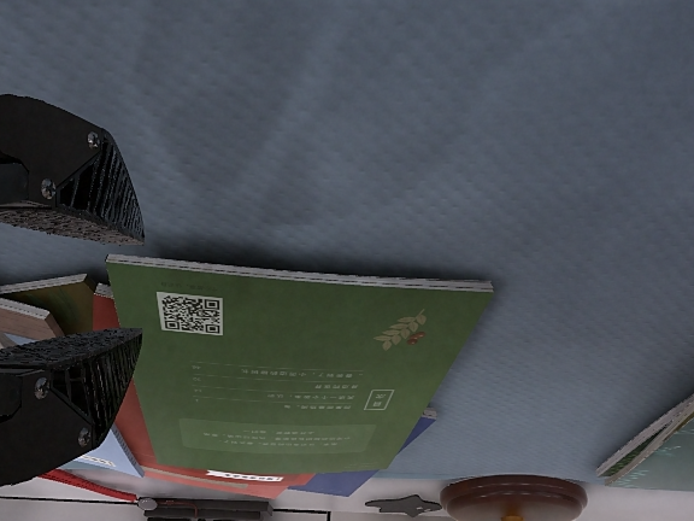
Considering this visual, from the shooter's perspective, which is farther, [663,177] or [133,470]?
[133,470]

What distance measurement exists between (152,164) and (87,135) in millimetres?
63

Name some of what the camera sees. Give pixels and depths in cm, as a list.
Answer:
- flat dark grey cutout (411, 502): 58.8 cm
- green book (342, 337): 26.2 cm
- red tassel (53, 474): 55.4 cm

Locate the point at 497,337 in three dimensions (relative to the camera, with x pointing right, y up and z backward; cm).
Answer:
(7.9, -4.0, -29.2)

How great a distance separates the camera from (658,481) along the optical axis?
417 mm

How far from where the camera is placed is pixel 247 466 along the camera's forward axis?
1.250 ft

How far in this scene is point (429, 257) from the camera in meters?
0.241

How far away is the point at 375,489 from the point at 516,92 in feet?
1.597

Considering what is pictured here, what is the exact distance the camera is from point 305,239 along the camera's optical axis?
234mm

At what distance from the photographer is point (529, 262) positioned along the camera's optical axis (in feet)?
0.788

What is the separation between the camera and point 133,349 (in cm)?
17.8

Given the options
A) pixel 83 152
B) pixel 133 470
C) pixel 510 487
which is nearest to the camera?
pixel 83 152

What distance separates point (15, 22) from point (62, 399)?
0.365ft

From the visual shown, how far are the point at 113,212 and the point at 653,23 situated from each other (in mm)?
160

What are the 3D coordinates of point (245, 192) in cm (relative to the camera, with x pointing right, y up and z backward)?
(-4.0, 2.6, -21.3)

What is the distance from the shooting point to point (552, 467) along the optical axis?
0.455 meters

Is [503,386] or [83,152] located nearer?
[83,152]

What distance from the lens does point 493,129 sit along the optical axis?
18.4 cm
